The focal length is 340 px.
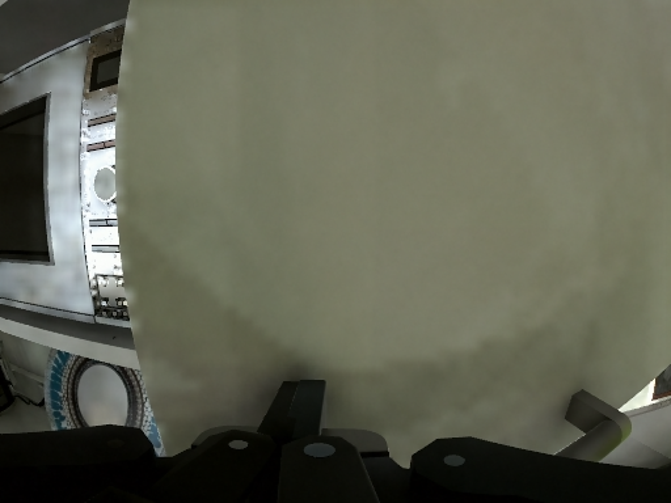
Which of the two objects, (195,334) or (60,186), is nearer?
(195,334)

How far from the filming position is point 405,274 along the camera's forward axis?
91 millimetres

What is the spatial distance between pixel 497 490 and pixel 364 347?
0.064 metres

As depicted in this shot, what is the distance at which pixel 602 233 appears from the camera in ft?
0.387

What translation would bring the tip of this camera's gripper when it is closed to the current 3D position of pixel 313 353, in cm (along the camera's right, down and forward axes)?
(0.2, -1.8, 0.1)

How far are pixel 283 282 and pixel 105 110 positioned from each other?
0.248 metres

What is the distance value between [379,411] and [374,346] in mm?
24

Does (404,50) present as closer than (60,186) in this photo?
Yes

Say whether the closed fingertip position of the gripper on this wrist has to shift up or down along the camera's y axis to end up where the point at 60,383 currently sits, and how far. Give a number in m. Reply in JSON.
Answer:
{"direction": "down", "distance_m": 0.289}

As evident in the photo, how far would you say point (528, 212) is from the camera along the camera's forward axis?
101 millimetres

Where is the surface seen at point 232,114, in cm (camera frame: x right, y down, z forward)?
(-2.3, -3.1, 7.1)

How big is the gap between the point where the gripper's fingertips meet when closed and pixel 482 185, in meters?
0.083

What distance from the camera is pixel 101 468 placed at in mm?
31

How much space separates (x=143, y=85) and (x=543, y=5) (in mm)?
137

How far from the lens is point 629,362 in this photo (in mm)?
155

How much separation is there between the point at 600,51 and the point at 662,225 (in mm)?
116

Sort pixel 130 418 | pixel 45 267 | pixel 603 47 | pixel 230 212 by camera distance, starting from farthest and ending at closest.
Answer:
pixel 130 418, pixel 45 267, pixel 603 47, pixel 230 212

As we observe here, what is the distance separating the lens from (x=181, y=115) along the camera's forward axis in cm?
6.8

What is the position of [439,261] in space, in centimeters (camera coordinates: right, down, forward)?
(2.9, 0.3, 9.4)

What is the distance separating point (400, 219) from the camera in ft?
0.288

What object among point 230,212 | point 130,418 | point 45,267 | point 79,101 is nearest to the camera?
point 230,212

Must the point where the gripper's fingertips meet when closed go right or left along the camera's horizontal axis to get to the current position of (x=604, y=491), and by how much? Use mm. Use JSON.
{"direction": "right", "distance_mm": 37}

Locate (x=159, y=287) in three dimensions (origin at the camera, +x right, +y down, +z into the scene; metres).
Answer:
(-0.042, 0.008, 0.073)

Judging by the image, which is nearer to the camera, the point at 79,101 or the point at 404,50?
the point at 404,50

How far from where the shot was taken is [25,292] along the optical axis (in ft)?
0.848

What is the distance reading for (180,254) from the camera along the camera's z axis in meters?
0.074

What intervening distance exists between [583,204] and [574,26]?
7.6 centimetres
